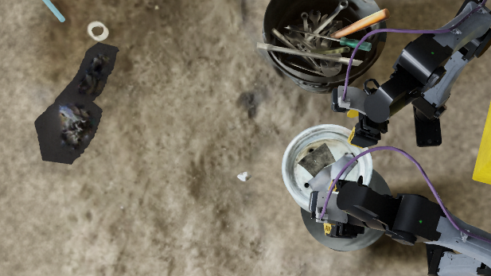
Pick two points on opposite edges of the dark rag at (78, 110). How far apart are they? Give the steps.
True size ≈ 37.7 cm
Endpoints: (42, 159), (115, 61)
Apparent size = √((115 − 42)² + (159 − 61)²) = 122 px
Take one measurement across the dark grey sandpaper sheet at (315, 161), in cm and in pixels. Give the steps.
True size ≈ 7.3 cm
Endpoints: (305, 169), (330, 151)
Apparent size = √((330 − 305)² + (169 − 151)²) = 31 px
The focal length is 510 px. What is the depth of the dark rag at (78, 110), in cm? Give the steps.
Distance from the camera = focal length × true size / apparent size = 510 × 37.7 / 122 = 157.6 cm
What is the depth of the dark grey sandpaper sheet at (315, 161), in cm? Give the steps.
Distance from the camera = focal length × true size / apparent size = 510 × 7.3 / 31 = 120.1 cm
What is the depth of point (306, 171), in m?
1.17
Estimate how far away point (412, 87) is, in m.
0.95
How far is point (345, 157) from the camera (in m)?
1.17
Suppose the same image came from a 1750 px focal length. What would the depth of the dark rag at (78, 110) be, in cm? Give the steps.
Distance from the camera = focal length × true size / apparent size = 1750 × 37.7 / 122 = 540.8 cm
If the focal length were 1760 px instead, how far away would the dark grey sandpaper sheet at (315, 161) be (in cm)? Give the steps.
Distance from the camera = focal length × true size / apparent size = 1760 × 7.3 / 31 = 414.5 cm
